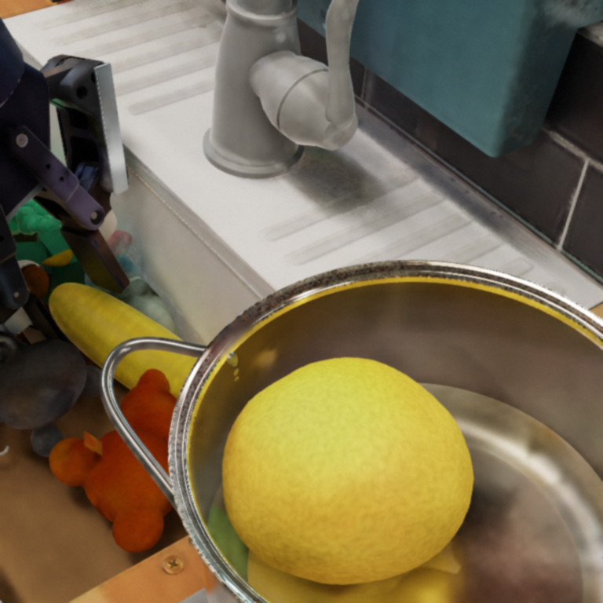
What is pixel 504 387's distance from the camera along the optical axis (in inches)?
13.25

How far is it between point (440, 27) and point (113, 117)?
14.9 cm

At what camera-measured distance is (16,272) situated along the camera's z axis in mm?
465

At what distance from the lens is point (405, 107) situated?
52.0 cm

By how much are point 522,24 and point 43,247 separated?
0.282 meters

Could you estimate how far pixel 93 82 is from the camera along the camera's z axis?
0.475 m

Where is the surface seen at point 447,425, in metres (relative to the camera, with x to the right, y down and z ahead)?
(0.039, 0.033, 0.296)

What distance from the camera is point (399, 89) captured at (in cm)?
46.6

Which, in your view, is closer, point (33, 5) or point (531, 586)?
point (531, 586)

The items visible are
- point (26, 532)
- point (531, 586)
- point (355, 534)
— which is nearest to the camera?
point (355, 534)

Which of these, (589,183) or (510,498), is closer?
(510,498)

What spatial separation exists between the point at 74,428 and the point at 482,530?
0.793 ft

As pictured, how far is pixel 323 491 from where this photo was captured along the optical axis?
0.907ft

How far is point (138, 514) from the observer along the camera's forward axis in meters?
0.435

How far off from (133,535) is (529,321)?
194 mm

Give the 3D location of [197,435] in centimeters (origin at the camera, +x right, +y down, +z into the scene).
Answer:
(-2.7, 3.5, 28.7)

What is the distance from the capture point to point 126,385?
0.514 metres
